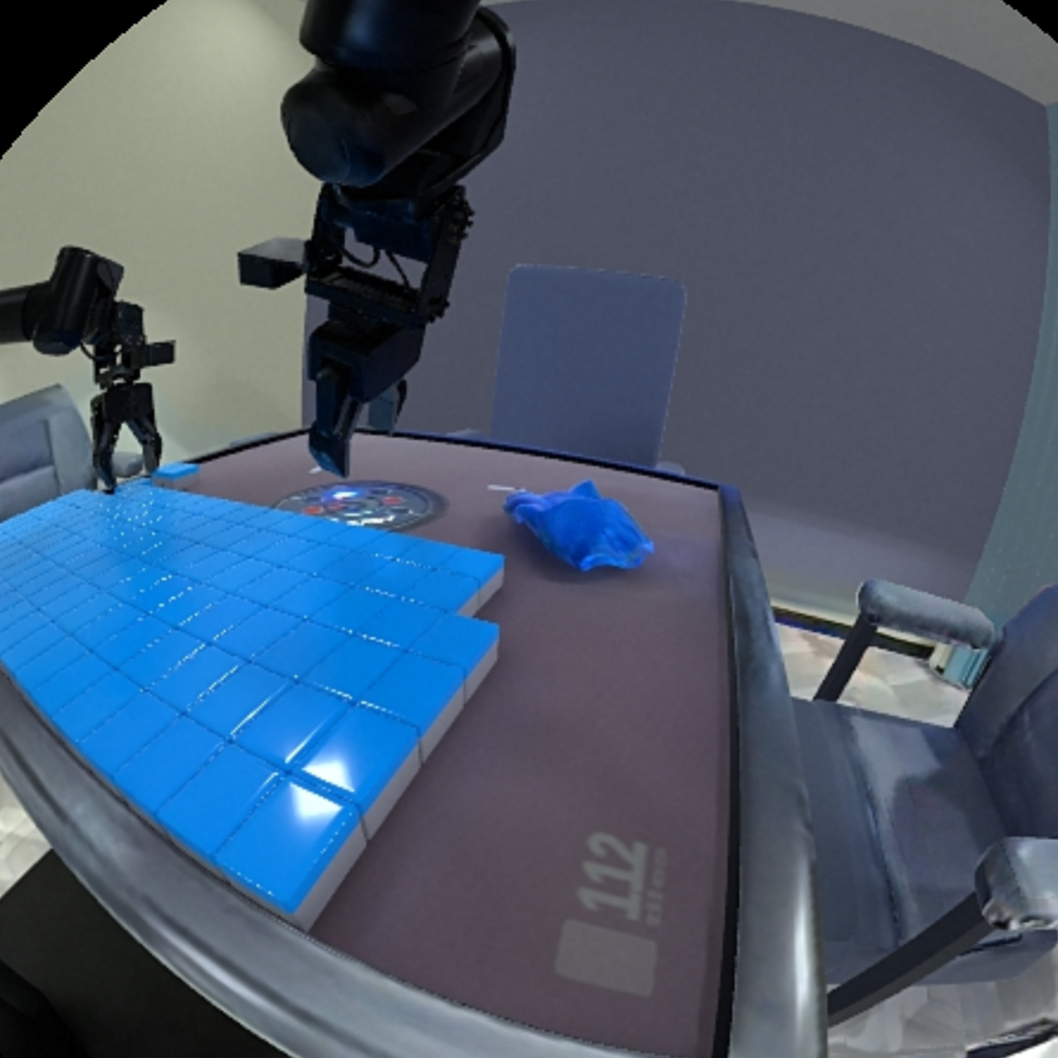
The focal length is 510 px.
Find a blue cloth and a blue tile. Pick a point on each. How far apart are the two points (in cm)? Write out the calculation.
Blue cloth: pixel (614, 529), depth ≈ 45.2 cm
Blue tile: pixel (376, 747), depth ≈ 20.0 cm
Offset across the image ≈ 17.5 cm
Depth offset = 45.2 − 20.0 = 25.2 cm
Distance = √(offset across the image² + depth offset²) = √(17.5² + 25.2²) = 30.7 cm
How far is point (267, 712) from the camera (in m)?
0.203
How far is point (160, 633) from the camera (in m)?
0.234
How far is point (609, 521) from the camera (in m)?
0.448
